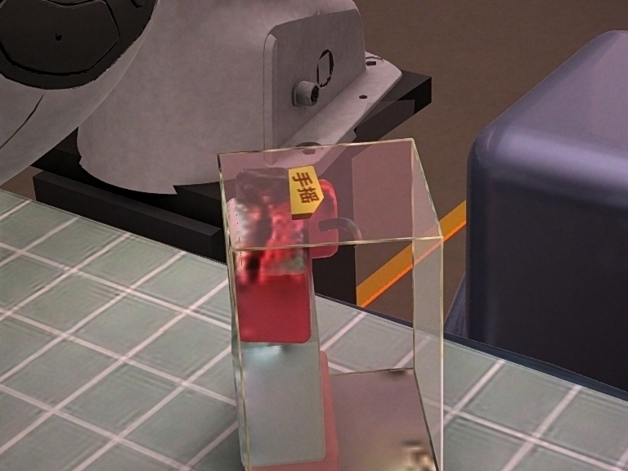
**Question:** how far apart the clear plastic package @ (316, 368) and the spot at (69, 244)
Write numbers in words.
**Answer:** two hundred sixty-five millimetres

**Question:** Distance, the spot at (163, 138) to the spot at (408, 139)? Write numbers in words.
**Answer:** two hundred twenty-nine millimetres

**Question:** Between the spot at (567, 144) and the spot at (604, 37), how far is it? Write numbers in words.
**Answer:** one hundred sixty millimetres

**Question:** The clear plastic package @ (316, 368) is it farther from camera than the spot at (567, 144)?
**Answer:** no

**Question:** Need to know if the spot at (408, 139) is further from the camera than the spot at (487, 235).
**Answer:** no

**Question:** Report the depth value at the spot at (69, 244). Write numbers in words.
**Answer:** seven hundred sixty-five millimetres

